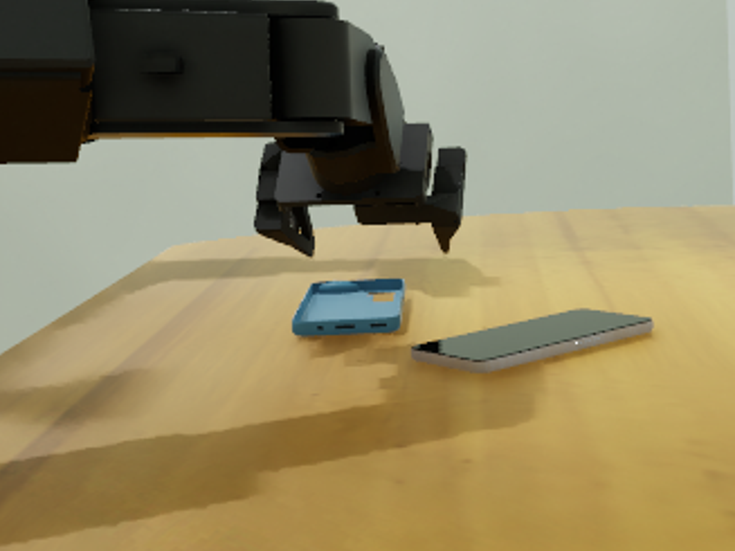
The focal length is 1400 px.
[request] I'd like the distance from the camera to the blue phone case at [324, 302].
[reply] 113.1 centimeters
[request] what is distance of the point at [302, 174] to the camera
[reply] 95.9 centimeters
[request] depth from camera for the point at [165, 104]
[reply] 78.1 centimeters
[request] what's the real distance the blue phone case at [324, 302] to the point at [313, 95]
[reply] 34.4 centimeters
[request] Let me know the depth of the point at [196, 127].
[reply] 79.4 centimeters
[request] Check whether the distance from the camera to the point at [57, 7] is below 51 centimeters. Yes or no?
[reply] no
